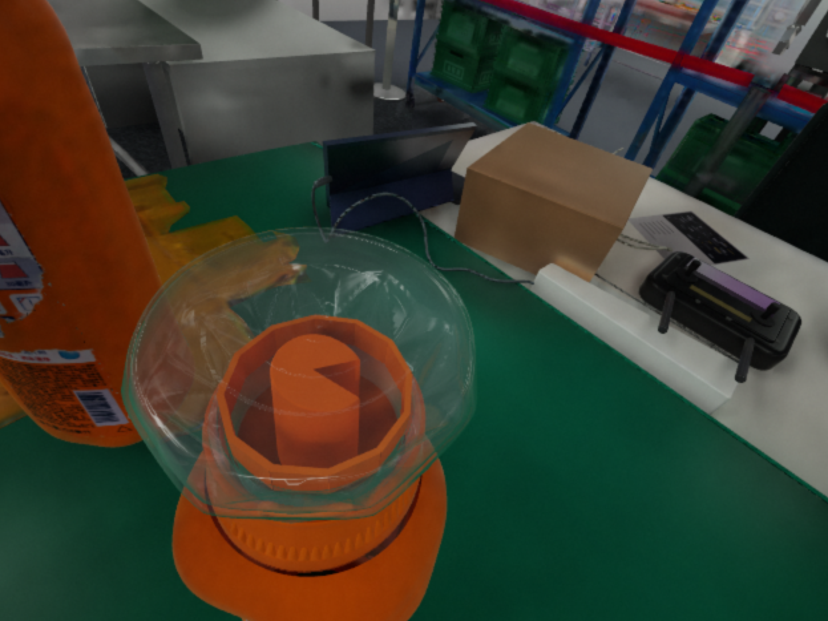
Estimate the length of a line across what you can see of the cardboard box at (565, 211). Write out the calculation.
Actual size ≈ 21.1 cm
Endpoints: (466, 174), (621, 232)
Size in the image = √((621 - 466)² + (232 - 174)²) = 165 px
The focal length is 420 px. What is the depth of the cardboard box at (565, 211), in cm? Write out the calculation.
Depth = focal length × actual size / size in the image = 420 × 21.1 / 165 = 53.7 cm
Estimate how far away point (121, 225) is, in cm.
18.7
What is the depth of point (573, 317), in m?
0.566
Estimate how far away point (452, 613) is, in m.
0.300
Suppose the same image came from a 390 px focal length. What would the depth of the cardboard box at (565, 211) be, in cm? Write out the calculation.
Depth = focal length × actual size / size in the image = 390 × 21.1 / 165 = 49.9 cm
